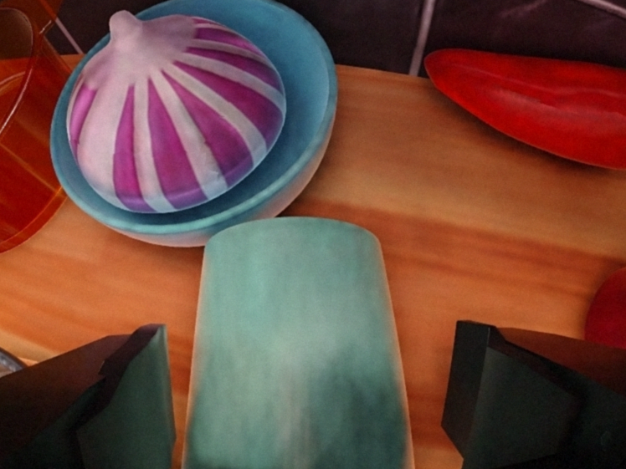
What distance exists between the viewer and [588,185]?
0.114 meters

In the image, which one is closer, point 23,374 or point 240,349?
point 23,374

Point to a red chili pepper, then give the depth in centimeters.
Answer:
(556, 103), 9.4 centimeters

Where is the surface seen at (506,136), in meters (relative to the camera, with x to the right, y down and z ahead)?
(0.061, -0.030, 0.120)

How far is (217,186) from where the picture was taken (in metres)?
0.090

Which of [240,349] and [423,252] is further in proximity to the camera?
[423,252]

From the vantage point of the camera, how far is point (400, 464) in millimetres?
62

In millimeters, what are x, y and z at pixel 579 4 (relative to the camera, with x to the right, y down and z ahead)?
(69, -57, 81)

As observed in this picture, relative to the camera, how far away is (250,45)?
0.092 m

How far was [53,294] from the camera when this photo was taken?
10.9 centimetres

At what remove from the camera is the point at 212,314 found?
7.1 cm

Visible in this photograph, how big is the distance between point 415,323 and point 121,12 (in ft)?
0.340

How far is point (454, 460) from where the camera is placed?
9.3 cm

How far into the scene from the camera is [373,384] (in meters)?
0.065

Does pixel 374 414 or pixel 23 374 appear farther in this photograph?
pixel 374 414

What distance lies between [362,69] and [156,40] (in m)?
0.071

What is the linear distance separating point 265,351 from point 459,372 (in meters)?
0.036

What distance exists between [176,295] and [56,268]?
4.2 centimetres
